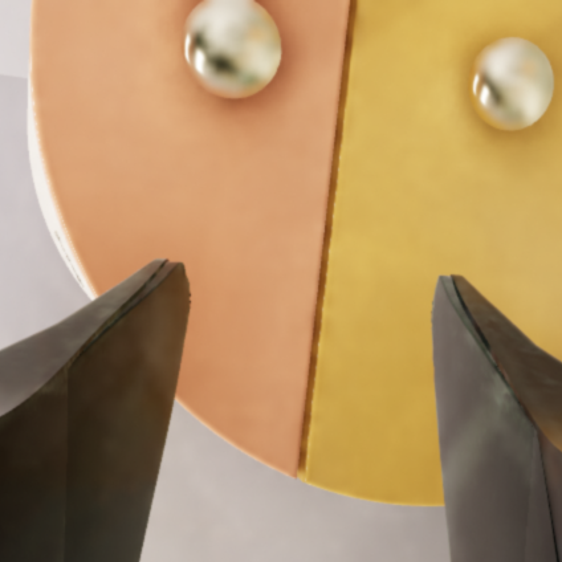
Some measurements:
### What side-to-side motion aligns the claw with the surface at <489, 1>? A rough figure will do.
0.04 m to the right

### Is the surface at <273, 134> right of the gripper or left of it?
Left

### Approach-axis distance from fingertips to the surface at <273, 134>, please. A rough figure will do.
0.07 m

### Should the end effector go left or right so it's aligned with the surface at <161, 40>?
Left

